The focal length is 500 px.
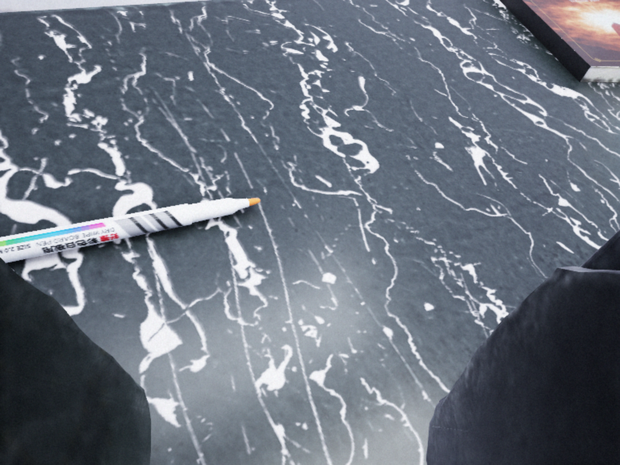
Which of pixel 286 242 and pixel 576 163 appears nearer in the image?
pixel 286 242

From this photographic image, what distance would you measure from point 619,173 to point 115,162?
0.322 m

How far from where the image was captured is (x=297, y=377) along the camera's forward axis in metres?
0.199

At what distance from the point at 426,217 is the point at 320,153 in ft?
0.232

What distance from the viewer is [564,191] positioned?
316 mm

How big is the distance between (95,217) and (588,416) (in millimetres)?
224

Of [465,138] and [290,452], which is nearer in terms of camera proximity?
[290,452]

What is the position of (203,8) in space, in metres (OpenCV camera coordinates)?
(-0.079, -0.165, 0.370)

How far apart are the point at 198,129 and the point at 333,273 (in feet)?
0.380

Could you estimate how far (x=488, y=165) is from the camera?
317 mm

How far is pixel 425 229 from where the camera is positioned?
0.268 m

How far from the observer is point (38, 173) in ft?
0.782

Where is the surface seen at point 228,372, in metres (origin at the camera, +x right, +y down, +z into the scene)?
(-0.031, 0.054, 0.194)

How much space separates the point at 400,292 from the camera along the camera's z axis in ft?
0.778

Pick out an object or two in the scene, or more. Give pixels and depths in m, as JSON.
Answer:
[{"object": "white pen", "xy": [78, 233], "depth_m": 0.209}]

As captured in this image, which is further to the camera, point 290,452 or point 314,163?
point 314,163

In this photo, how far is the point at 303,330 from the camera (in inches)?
8.39

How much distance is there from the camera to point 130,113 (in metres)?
0.279
